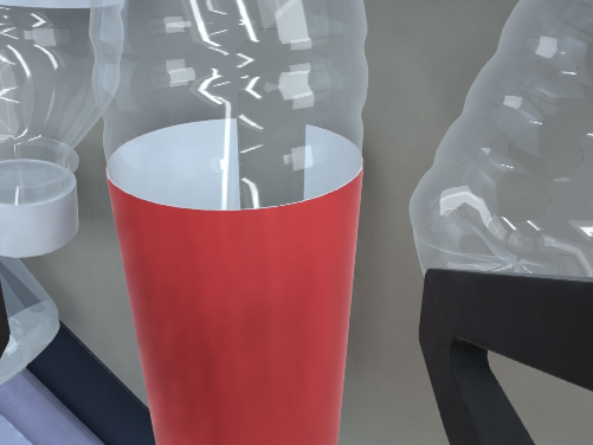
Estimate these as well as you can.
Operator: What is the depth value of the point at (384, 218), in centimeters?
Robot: Approximately 15.1 centimeters.
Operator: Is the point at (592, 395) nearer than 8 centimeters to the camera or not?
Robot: Nope.
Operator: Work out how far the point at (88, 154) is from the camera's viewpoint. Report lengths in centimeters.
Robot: Approximately 16.8 centimeters.
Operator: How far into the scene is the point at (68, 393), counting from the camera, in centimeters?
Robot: Approximately 23.7 centimeters.
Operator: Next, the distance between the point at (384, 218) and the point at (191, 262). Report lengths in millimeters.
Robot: Approximately 72 millimeters.
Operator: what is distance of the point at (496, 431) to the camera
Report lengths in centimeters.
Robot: Approximately 6.6 centimeters.
